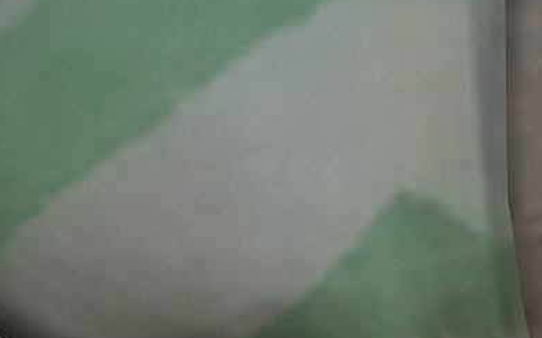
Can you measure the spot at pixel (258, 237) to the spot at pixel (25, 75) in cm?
2.9

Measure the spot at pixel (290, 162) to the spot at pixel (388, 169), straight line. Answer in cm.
1.0

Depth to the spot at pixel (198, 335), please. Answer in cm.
11.5

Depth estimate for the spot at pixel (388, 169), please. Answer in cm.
10.5

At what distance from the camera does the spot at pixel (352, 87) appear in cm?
10.2

